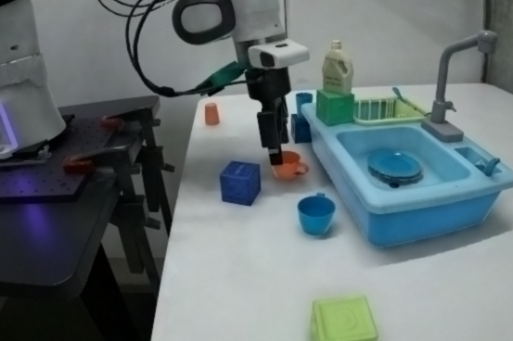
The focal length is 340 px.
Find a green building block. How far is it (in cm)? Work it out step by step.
Position in the image: (337, 105)
Edges: (333, 125), (335, 93)
Apparent size = sqrt((335 - 333)^2 + (125 - 93)^2) = 32 px
Physical size: about 5.6 cm
Depth = focal length * physical size / apparent size = 340 * 5.6 / 32 = 59.5 cm
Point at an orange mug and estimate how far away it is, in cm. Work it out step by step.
Position in the image: (292, 169)
Edges: (272, 169), (299, 161)
Apparent size = sqrt((299 - 272)^2 + (169 - 161)^2) = 28 px
Physical size: about 5.2 cm
Depth = focal length * physical size / apparent size = 340 * 5.2 / 28 = 63.1 cm
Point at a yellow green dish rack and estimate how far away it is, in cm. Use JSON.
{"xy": [406, 110], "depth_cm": 65.8}
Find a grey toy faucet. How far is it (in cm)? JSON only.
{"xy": [435, 128], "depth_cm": 51.7}
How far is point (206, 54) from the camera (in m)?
1.109
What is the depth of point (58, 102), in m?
1.145
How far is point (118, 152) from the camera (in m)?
0.422
